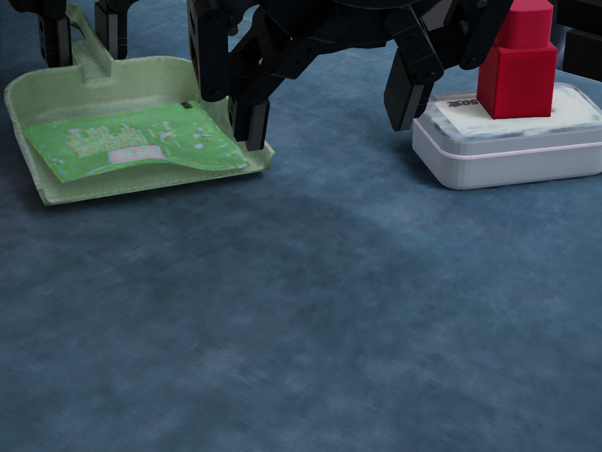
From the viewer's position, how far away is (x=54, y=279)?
594mm

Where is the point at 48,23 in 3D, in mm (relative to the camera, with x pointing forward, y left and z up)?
(739, 140, 112)

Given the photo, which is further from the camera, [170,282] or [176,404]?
[170,282]

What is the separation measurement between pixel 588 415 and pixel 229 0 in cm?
21.2

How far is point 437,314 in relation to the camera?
0.572m

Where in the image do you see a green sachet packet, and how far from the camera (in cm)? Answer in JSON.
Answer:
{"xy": [69, 140], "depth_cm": 69.7}

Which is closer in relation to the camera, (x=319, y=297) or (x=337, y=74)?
(x=319, y=297)

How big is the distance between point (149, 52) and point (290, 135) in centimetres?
16.1

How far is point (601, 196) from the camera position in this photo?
26.78 inches

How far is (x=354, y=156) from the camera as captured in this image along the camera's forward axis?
71.9 cm

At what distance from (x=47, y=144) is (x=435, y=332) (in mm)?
250

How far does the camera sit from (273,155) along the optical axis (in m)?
0.719

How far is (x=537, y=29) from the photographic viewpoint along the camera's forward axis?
0.675 metres

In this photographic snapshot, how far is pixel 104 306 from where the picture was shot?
1.882 ft

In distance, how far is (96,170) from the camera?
65.8 centimetres

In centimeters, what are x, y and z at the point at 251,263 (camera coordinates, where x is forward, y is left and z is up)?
(61.0, 2.3, -1.7)

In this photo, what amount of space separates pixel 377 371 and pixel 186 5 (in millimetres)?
483

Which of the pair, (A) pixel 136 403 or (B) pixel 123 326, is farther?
(B) pixel 123 326
